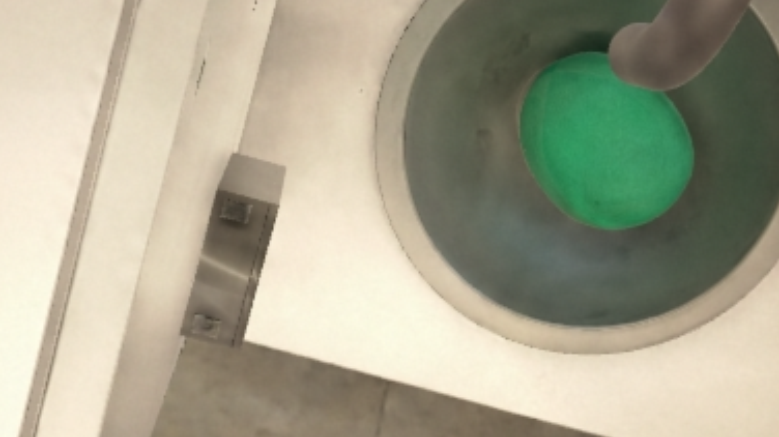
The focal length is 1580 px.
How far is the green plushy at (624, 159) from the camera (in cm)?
60.8
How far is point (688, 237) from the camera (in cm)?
62.7
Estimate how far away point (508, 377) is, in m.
0.61
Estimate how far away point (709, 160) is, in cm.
63.1
